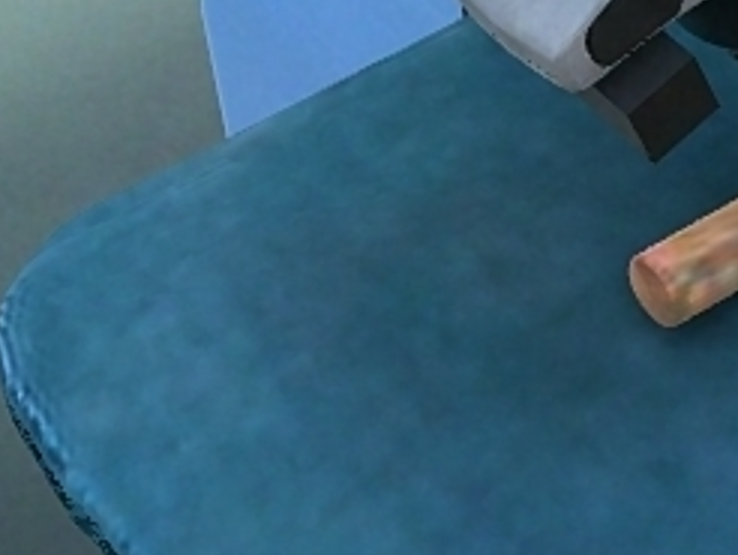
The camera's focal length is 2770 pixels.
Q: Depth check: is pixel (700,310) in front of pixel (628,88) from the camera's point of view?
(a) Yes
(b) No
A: b
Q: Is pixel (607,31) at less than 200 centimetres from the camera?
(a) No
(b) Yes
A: b
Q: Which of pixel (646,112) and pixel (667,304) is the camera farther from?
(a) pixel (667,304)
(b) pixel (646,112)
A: a
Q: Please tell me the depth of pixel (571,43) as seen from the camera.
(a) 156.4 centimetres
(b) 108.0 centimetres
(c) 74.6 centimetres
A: c
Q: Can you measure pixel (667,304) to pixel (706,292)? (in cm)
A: 1.3 centimetres
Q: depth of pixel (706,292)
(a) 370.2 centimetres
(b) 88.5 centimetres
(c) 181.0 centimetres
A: b
